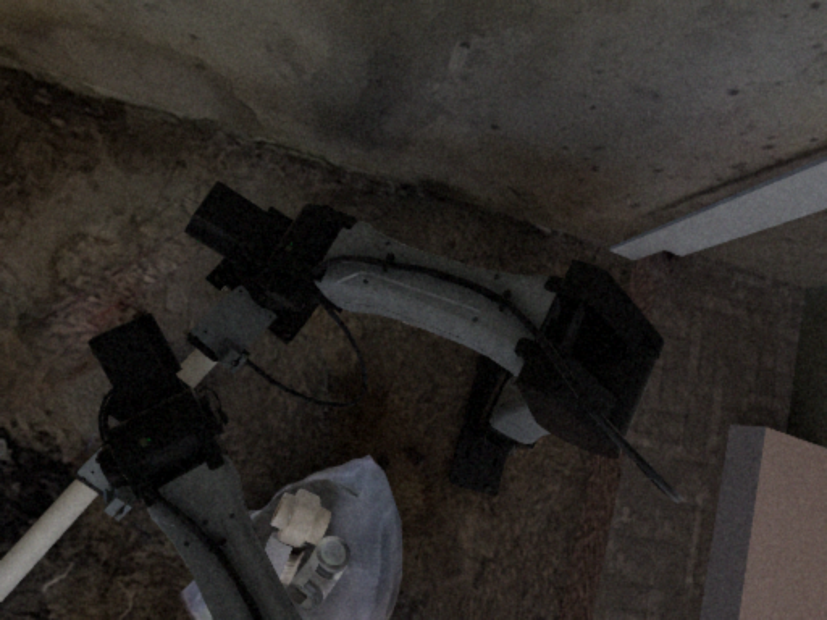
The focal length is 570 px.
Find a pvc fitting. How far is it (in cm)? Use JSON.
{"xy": [331, 552], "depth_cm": 67.9}
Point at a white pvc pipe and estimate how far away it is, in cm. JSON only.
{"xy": [68, 501], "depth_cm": 61.0}
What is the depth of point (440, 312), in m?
0.39
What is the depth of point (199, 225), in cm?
49.9
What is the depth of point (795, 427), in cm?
83.0
